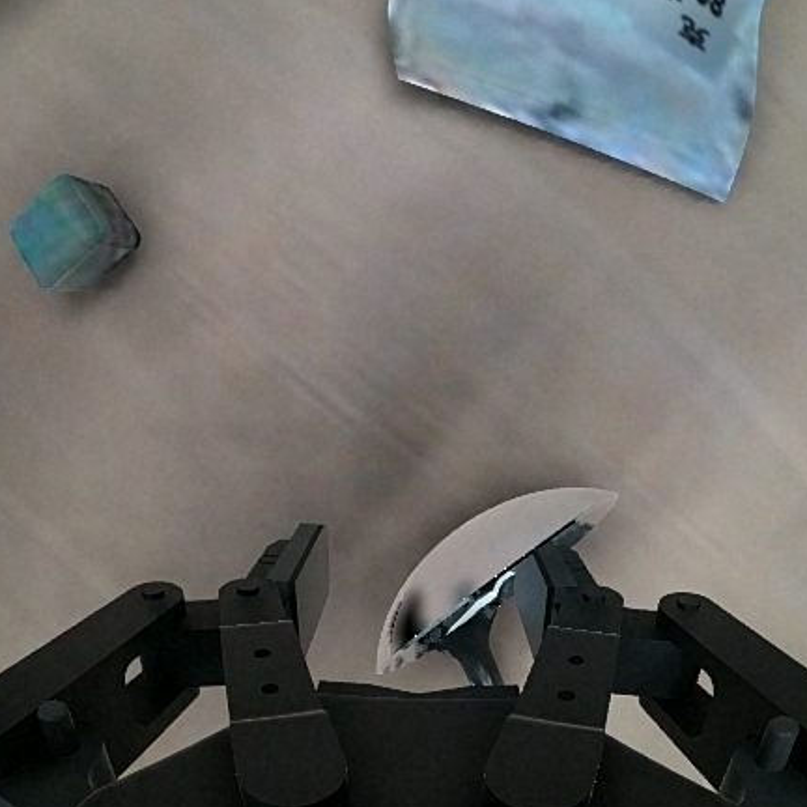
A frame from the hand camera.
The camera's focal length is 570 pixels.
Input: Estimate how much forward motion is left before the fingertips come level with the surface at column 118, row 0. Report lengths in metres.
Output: ~0.014 metres
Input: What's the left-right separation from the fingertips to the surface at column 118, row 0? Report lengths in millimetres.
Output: Left: 99 millimetres
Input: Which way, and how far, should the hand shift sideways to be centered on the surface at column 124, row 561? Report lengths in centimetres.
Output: Left: 9.9 centimetres
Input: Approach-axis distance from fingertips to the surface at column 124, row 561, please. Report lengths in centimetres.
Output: ~1.8 centimetres
